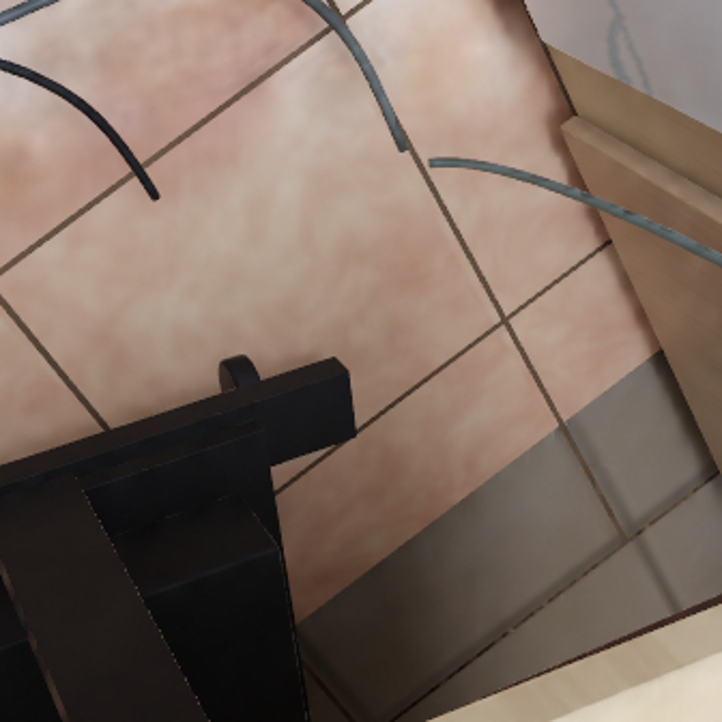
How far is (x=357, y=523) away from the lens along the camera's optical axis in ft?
4.868

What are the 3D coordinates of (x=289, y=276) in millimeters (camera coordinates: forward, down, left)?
(1317, -76, 65)

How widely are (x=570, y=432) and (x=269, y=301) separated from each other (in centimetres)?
42.2

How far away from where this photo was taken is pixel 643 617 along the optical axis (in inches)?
69.59

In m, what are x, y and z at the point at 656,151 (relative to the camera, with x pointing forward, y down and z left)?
(1.197, -0.168, -0.238)

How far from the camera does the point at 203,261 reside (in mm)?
1273

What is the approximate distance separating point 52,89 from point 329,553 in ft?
1.900

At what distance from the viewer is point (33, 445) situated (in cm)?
128.3

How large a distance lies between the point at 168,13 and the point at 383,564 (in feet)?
2.134

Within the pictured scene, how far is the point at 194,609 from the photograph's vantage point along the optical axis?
3.757 ft

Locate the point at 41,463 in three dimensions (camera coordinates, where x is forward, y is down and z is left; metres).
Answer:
(1.173, 0.083, 0.259)

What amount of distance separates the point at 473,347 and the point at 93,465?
0.433 meters

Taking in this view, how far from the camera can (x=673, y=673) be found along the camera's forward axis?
0.586m

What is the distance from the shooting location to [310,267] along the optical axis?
4.340 ft

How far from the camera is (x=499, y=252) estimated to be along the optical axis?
140.6 cm

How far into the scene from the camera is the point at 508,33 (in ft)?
4.271

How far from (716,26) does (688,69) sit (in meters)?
0.077

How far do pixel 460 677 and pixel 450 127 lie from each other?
679 millimetres
